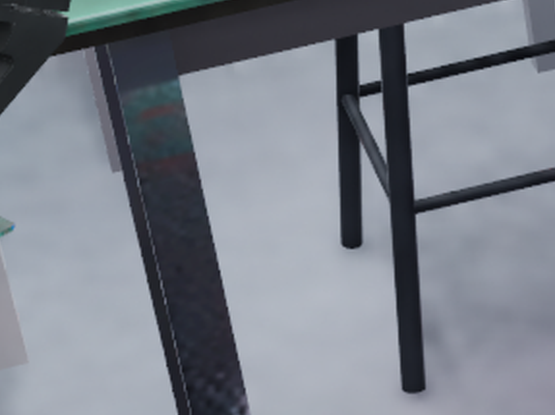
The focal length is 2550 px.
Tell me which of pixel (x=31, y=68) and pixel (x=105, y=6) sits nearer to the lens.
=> Pixel (x=31, y=68)
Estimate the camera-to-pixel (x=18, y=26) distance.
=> 73.1 centimeters
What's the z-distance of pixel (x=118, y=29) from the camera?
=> 108.4 centimeters
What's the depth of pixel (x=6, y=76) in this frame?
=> 74.1 centimeters
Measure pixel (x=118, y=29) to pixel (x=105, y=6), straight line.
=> 1.9 centimeters
